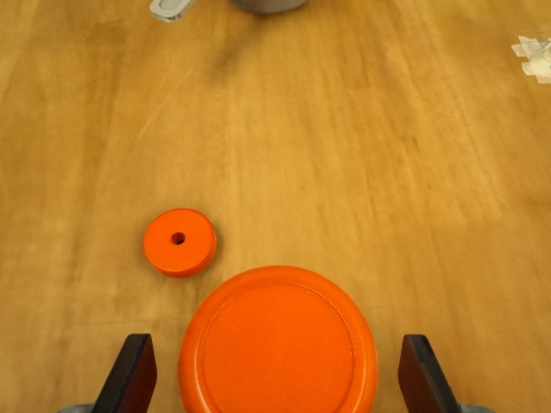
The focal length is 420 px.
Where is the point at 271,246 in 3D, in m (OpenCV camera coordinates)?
(-0.002, 0.021, 0.228)

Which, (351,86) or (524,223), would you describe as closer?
(524,223)

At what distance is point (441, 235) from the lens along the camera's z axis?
22.9 centimetres

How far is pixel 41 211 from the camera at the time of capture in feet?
0.79

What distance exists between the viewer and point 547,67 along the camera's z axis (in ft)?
0.96

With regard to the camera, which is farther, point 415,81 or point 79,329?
point 415,81

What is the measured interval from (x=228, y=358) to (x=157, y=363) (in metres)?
0.10

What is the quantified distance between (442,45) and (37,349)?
317 millimetres

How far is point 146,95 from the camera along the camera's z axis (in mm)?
287

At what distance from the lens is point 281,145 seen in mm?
263

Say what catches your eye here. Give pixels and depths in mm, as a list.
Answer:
- orange disc [165,224]: 224 mm

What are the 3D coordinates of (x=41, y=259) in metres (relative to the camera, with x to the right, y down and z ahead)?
(-0.124, 0.028, 0.227)

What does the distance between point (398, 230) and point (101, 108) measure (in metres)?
0.20

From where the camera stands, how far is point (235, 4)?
0.33 meters

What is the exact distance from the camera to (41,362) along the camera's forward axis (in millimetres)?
200

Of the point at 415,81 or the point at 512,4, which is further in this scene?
the point at 512,4

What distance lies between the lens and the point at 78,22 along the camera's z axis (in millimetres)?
327

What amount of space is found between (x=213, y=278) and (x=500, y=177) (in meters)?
0.18
